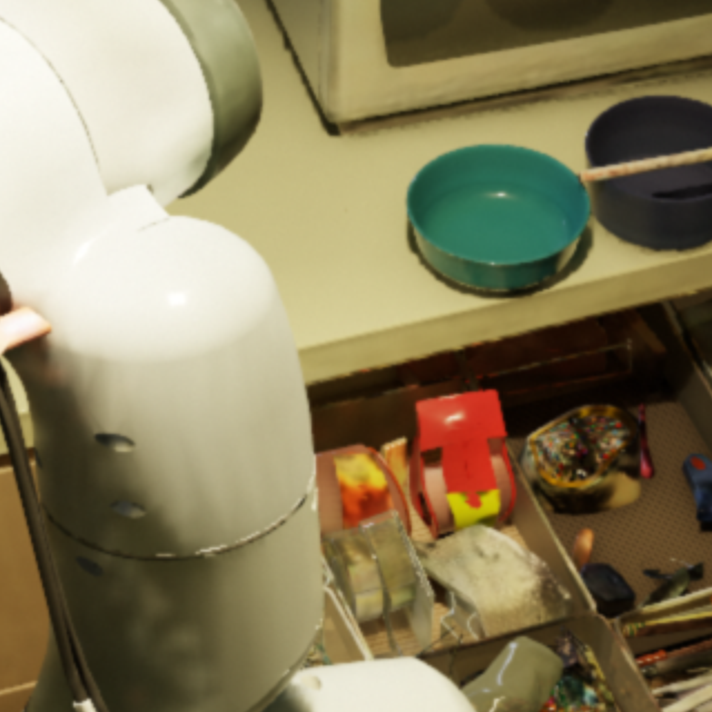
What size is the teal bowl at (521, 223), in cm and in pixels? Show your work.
Physical span ~ 11.5 cm
Edge pixels: (409, 218), (589, 218)
Span in pixels = 589 - 409 = 180 px
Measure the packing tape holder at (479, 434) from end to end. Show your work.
Physical span ~ 8.8 cm
Edge pixels: (447, 396), (468, 526)
Span in pixels = sqrt((468 - 447)**2 + (526 - 396)**2) = 132 px
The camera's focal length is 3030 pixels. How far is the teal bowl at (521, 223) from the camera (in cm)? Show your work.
Distance = focal length * physical span / span in pixels = 3030 * 11.5 / 180 = 193.6 cm
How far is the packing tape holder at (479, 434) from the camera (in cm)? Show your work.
Distance = focal length * physical span / span in pixels = 3030 * 8.8 / 132 = 202.0 cm
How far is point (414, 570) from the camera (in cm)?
193.7
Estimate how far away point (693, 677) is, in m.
1.932
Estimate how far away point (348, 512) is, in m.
1.985
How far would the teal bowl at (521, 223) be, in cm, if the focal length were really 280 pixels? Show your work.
Distance = focal length * physical span / span in pixels = 280 * 11.5 / 180 = 17.9 cm
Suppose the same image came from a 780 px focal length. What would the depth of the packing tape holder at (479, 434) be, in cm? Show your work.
Distance = focal length * physical span / span in pixels = 780 * 8.8 / 132 = 52.0 cm
